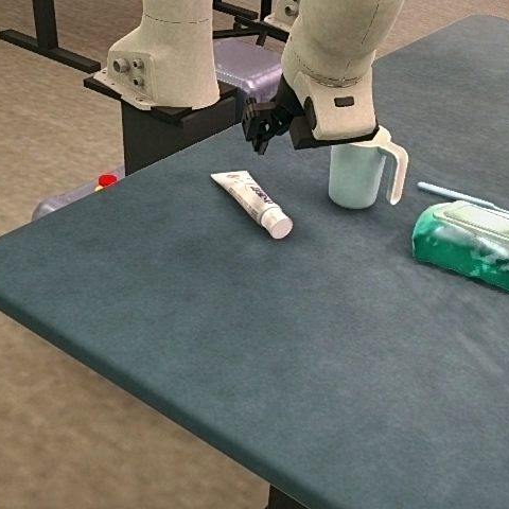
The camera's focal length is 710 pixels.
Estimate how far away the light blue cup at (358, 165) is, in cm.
98.8
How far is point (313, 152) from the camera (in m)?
1.118
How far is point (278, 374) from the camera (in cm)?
70.7
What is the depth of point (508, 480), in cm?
63.2
